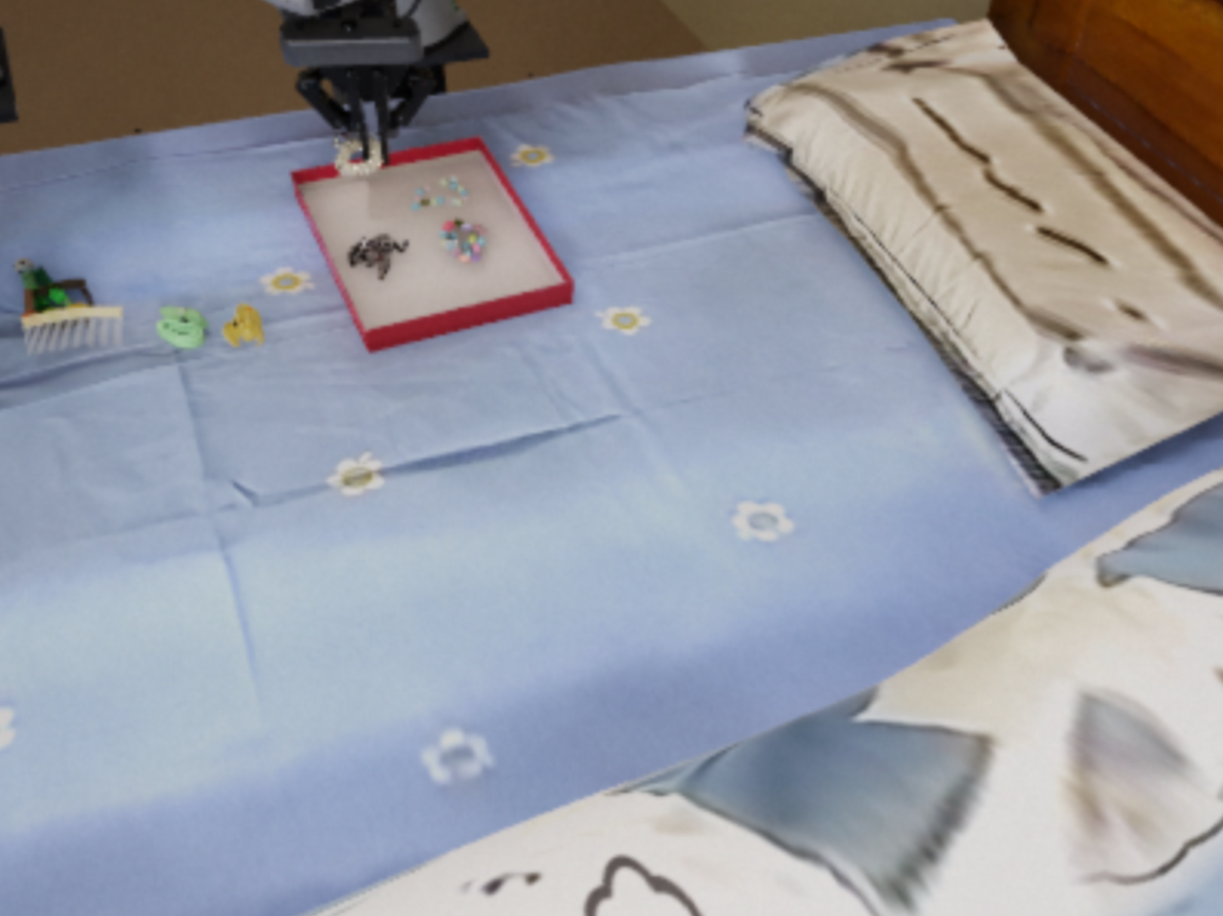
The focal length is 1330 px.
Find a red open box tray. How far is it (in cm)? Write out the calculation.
Pixel: (354, 207)
Edges: (325, 263), (531, 213)
Size in pixels = √((531 − 325)² + (263 − 213)²) = 212 px
Real size ≈ 22.2 cm
Distance = focal length × real size / size in pixels = 1330 × 22.2 / 212 = 139.3 cm
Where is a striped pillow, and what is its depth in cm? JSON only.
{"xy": [990, 229], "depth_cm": 138.2}
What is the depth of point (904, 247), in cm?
140.6
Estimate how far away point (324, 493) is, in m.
1.12
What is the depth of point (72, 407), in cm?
117.1
